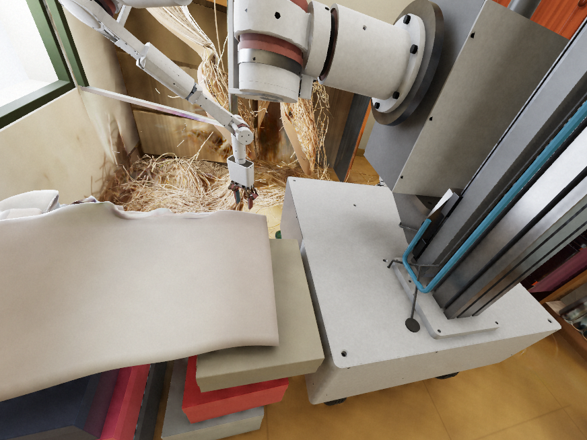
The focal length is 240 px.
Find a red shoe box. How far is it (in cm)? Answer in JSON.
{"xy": [239, 406], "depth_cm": 46.9}
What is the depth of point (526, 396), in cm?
84.1
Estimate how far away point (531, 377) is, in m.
0.903
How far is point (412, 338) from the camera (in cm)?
42.6
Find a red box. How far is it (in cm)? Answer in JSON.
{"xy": [205, 389], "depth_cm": 33.3}
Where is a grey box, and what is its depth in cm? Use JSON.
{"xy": [220, 434], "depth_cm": 53.9}
